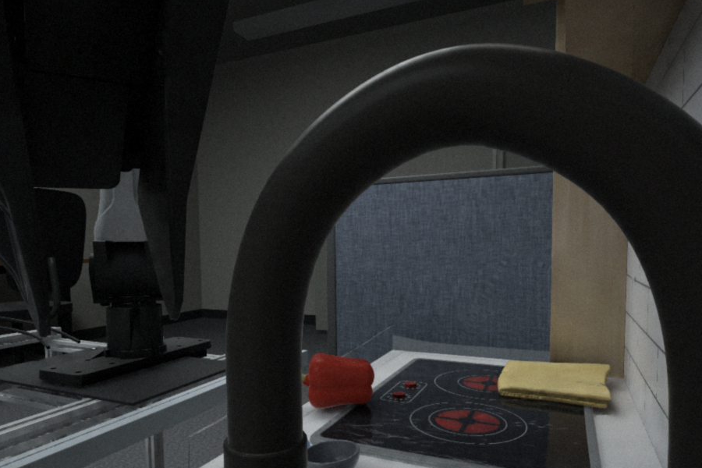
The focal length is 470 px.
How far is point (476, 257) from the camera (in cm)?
68.5
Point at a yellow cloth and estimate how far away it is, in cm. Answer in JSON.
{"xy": [590, 379], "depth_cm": 46.0}
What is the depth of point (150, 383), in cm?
48.9
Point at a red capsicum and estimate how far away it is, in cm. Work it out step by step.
Position in the image: (350, 381)
Endpoints: (338, 356), (338, 405)
Apparent size = 405 - 356 = 49 px
True size ≈ 4.4 cm
Distance = focal length × true size / apparent size = 470 × 4.4 / 49 = 42.2 cm
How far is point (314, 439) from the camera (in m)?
0.346
